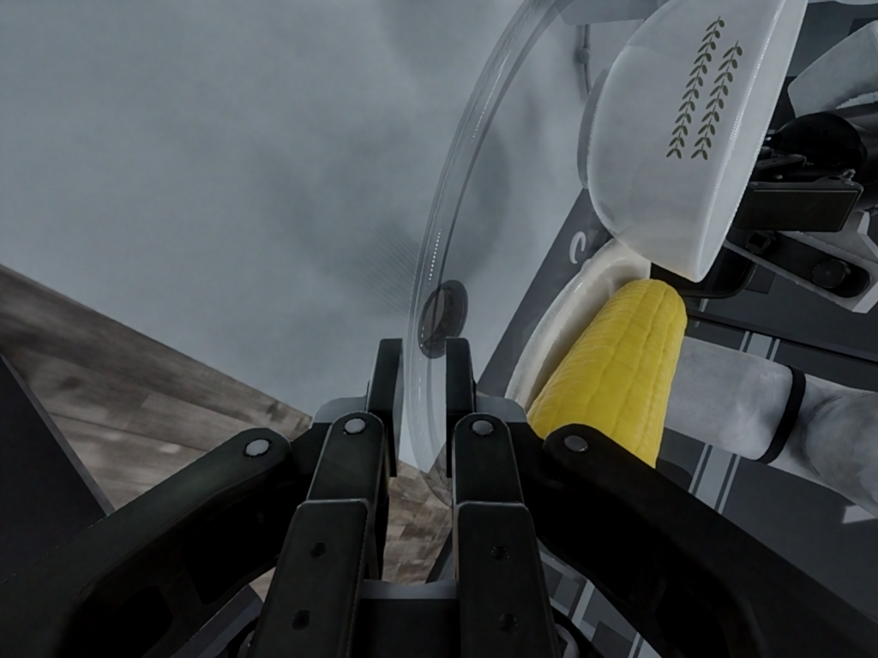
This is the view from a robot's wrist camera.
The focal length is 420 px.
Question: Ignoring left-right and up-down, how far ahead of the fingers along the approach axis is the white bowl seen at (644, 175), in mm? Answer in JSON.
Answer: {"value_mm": 21}

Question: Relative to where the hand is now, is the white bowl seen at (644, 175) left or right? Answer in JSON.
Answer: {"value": "right"}

